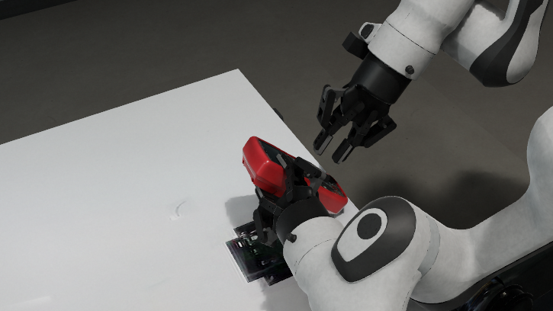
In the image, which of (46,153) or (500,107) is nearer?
(46,153)

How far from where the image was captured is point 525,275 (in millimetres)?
1131

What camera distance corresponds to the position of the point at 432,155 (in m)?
2.23

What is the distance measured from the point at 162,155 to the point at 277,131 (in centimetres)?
22.1

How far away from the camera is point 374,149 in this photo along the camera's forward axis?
229.4 centimetres

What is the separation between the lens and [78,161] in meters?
1.26

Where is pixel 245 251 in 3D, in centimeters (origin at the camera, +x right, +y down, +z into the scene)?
(-4.7, 14.7, 101.6)

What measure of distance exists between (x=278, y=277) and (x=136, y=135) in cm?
49.8

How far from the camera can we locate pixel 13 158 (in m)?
1.30

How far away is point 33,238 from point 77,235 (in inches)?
3.02

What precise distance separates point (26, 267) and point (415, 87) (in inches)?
72.63

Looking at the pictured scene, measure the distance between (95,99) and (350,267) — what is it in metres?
2.27

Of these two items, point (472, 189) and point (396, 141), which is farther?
point (396, 141)

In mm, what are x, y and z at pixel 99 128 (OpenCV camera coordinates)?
(-360, -55, 1350)

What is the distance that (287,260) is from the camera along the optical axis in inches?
32.99

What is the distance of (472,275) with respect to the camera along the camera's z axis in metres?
0.77

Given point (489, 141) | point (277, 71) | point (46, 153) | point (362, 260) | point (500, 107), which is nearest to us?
point (362, 260)

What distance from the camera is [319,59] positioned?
284.2 cm

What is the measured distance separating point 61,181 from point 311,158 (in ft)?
1.52

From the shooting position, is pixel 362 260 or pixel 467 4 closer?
pixel 362 260

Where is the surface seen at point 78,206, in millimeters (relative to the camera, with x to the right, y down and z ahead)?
(-346, 90, 1154)

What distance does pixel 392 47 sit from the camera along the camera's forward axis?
0.92 metres

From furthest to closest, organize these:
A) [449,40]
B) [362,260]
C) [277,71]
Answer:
[277,71]
[449,40]
[362,260]
